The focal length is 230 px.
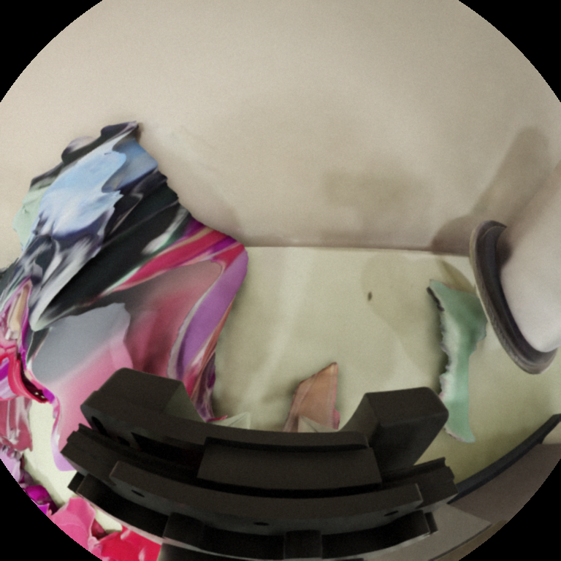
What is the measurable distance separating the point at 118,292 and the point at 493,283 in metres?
0.234

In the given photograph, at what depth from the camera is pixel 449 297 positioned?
7.20 inches

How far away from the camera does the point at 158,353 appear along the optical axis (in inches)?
4.01

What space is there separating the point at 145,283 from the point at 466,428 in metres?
0.265

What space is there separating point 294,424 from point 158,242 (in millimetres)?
159

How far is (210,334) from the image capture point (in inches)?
5.73

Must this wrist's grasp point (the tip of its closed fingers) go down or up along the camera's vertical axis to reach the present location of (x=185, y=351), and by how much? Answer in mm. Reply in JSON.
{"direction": "up", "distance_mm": 52}

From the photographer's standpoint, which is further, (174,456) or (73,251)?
(73,251)

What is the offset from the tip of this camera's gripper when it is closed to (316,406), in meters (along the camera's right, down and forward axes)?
(0.030, -0.007, 0.005)

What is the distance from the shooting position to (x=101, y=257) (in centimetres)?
10.2

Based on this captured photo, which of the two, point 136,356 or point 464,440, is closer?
point 136,356

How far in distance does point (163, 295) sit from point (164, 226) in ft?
0.214

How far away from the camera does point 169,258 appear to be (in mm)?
152

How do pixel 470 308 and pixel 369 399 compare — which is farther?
pixel 470 308

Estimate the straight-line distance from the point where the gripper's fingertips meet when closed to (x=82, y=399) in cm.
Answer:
11.8

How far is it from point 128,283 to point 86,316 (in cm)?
4.5

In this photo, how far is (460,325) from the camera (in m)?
0.154

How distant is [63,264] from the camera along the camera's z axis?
0.076m

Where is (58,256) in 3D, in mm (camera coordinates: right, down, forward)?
(-116, -13, 78)

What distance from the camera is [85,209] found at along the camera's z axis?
0.085m

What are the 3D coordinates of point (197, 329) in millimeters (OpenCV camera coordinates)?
(-54, 32, 139)

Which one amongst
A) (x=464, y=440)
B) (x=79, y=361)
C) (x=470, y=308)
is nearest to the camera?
(x=79, y=361)

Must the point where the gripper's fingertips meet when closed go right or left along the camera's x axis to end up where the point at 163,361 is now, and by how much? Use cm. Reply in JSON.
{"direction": "left", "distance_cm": 5.6}

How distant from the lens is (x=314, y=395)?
0.483 ft

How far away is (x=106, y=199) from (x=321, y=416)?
188 mm

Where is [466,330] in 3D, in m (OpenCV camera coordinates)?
(0.161, 0.043, 0.149)

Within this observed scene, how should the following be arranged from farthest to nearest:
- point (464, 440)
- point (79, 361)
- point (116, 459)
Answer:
point (464, 440)
point (79, 361)
point (116, 459)
